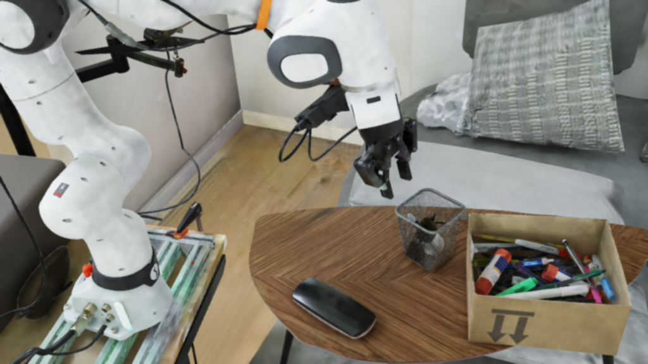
Please tell me the depth of the black glasses case at column 350, row 325 as seen from the camera.
Approximately 1.06 m.
Please tell me the depth of the cushion at column 572, row 64 as seen from the camera.
Approximately 2.03 m.
Please tell me the depth of the point at column 221, row 245 as seen from the camera.
Approximately 1.57 m.
Please tell me the depth of the point at column 543, row 70 as seen from the camera.
Approximately 2.07 m.
Please tell me the depth of the point at column 48, row 25 as seen from the camera.
Approximately 0.88 m.
Please tell me the depth of the point at column 550, row 41 as seen from the camera.
Approximately 2.08 m.
Next, the distance between the point at column 550, row 41 and the cushion at column 572, row 64.
Approximately 0.11 m.
